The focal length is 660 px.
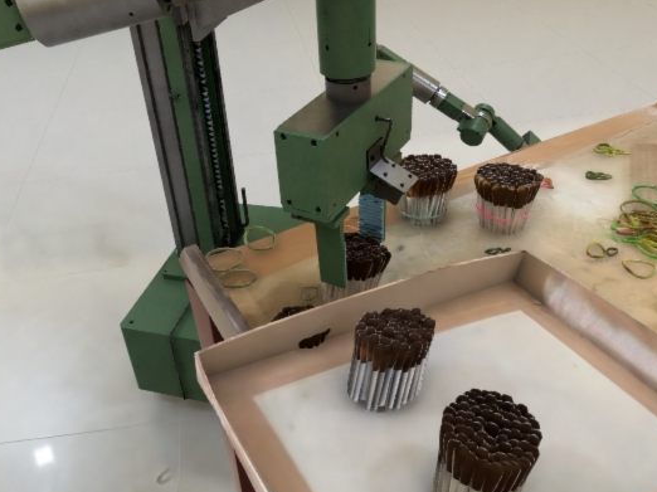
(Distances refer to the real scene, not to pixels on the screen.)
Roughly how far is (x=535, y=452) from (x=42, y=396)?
4.629 feet

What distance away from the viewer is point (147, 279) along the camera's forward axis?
1.886 meters

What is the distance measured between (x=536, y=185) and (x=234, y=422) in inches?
15.62

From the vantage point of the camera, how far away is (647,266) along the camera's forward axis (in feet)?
2.173

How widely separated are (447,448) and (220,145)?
1109 millimetres

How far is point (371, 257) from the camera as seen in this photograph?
60.0cm

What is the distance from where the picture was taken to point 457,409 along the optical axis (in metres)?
0.415

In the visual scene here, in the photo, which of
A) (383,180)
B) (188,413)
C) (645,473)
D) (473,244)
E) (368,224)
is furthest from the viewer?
(188,413)

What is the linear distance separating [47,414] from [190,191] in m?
0.636

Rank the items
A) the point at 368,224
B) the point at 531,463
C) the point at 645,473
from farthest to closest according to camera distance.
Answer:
the point at 368,224 → the point at 645,473 → the point at 531,463

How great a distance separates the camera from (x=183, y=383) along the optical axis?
1.420m

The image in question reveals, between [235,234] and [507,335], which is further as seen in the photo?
[235,234]

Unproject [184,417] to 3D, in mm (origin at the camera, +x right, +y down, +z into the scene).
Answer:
(-324, 385, 1472)

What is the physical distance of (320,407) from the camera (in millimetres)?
477

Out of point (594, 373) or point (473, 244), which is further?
point (473, 244)

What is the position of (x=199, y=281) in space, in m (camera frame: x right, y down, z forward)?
(-0.124, 0.034, 0.627)

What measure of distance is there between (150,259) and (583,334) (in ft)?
5.172

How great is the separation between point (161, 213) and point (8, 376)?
30.45 inches

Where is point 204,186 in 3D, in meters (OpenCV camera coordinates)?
(-0.253, -0.121, 1.333)

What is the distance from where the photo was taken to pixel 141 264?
6.389 ft

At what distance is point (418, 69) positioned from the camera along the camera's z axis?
1.548 metres

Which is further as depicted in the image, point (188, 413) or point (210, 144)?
point (188, 413)

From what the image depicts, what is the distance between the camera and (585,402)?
1.684 ft
